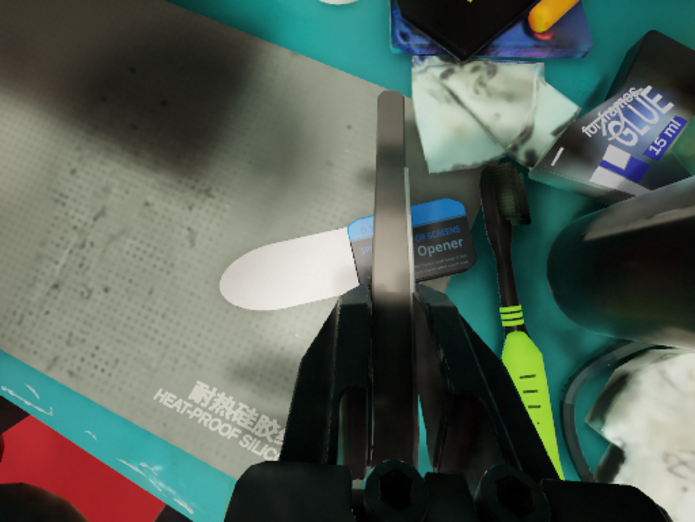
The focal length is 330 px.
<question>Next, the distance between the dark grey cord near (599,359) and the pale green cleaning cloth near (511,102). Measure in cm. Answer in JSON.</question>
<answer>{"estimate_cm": 12.9}</answer>
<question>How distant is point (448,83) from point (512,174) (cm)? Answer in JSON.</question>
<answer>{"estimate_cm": 6.0}</answer>
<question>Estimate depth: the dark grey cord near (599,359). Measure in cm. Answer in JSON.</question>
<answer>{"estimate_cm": 15.2}</answer>
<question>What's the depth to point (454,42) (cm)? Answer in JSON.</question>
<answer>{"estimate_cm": 16.9}</answer>
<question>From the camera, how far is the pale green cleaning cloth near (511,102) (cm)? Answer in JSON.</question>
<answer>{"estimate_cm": 16.5}</answer>
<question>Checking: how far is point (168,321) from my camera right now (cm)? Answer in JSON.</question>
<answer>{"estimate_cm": 17.1}</answer>
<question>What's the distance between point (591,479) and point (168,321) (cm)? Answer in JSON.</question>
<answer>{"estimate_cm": 21.2}</answer>
